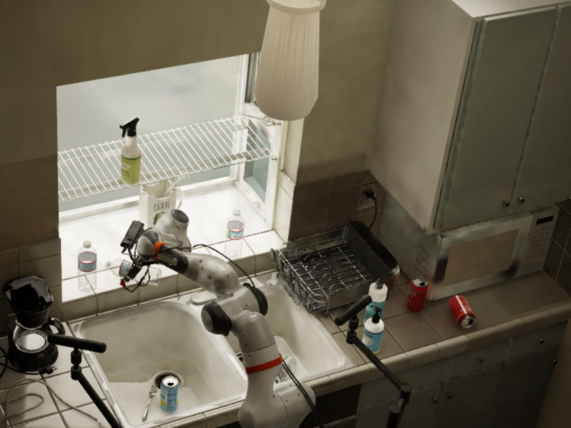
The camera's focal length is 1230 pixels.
what depth is the black coffee maker near (37, 297) at
Give it in m. -> I'd say 3.97 metres.
Estimate how far from the lens the wire shelf near (65, 193) is. Give it in m. -> About 4.17 metres.
Need depth of the dish rack cutlery holder near (379, 255) from the camera. Give it in m. -> Approximately 4.55 metres.
So how far away from us is the cupboard door near (500, 59) in this picture, in m? -> Depth: 3.88 metres.
